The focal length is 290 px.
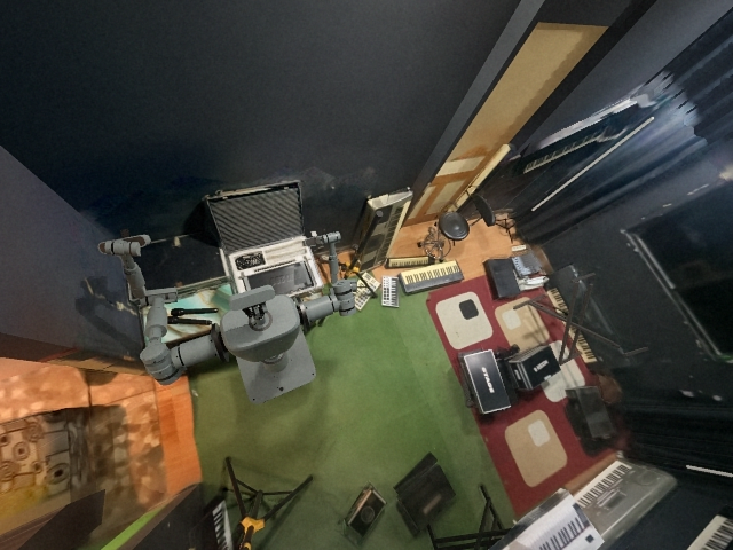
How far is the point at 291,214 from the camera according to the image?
6.185 feet

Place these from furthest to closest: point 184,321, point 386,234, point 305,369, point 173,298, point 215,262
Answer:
point 386,234 → point 305,369 → point 215,262 → point 184,321 → point 173,298

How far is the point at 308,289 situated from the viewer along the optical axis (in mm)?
1962

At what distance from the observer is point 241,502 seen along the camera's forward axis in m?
1.718

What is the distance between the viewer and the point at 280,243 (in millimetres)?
1990

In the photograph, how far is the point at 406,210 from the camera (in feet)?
7.956

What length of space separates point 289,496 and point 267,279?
1439mm

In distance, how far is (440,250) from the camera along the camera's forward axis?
3193 millimetres

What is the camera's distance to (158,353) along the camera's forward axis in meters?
1.051

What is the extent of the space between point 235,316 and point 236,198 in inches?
31.97

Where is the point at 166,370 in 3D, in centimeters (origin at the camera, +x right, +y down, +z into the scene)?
(-74.4, 35.6, 107.8)

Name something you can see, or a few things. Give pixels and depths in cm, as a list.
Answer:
- white foam insert [275,254]: 195.0 cm
- black case [483,370]: 264.1 cm
- black stool [458,225]: 283.6 cm
- open case [246,213]: 173.9 cm
- small black speaker [365,508]: 213.9 cm
- white mini keyboard [388,285]: 298.3 cm

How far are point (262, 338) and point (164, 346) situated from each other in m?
0.356

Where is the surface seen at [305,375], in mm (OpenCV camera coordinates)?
(-459, 750, 2166)

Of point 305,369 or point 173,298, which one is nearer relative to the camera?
point 173,298

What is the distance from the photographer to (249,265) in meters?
1.887

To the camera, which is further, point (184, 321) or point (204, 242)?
point (204, 242)

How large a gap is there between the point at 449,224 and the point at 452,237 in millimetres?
147
